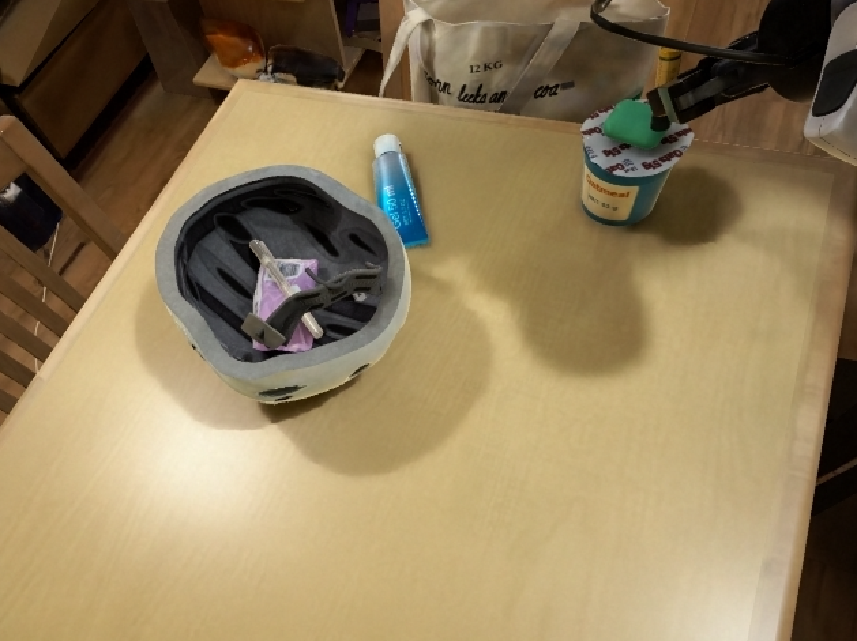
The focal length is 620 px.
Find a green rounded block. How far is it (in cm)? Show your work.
Position in the image: (636, 117)
Endpoints: (630, 144), (643, 103)
Span in pixels = √((643 − 630)² + (144 − 103)²) = 43 px
Physical span ≈ 4.1 cm
Depth = focal length × physical span / span in pixels = 620 × 4.1 / 43 = 59.1 cm
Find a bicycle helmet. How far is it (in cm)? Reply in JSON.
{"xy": [218, 324], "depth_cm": 61.9}
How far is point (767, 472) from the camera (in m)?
0.502
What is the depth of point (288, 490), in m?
0.580
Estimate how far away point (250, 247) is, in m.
0.650
